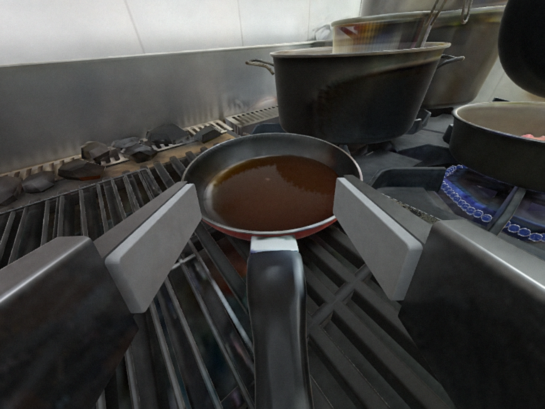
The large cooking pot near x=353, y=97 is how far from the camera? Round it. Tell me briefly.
The large cooking pot near x=353, y=97 sits 27 cm from the camera.

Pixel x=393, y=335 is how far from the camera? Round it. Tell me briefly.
Pixel x=393, y=335 sits 13 cm from the camera.

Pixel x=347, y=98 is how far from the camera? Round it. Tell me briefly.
Pixel x=347, y=98 sits 27 cm from the camera.

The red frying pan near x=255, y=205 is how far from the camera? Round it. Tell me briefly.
The red frying pan near x=255, y=205 sits 20 cm from the camera.

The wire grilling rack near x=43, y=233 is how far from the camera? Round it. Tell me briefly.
The wire grilling rack near x=43, y=233 sits 18 cm from the camera.

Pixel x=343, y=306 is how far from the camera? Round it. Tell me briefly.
Pixel x=343, y=306 sits 14 cm from the camera.

